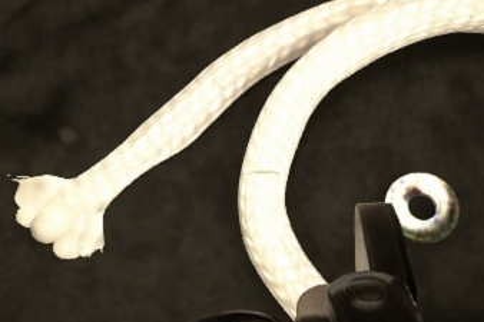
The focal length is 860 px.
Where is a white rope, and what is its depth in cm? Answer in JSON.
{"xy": [334, 25], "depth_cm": 26.1}
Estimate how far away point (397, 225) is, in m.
0.152
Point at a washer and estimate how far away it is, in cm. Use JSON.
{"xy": [407, 189], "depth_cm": 25.4}
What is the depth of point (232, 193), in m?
0.248
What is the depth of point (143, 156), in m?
0.244
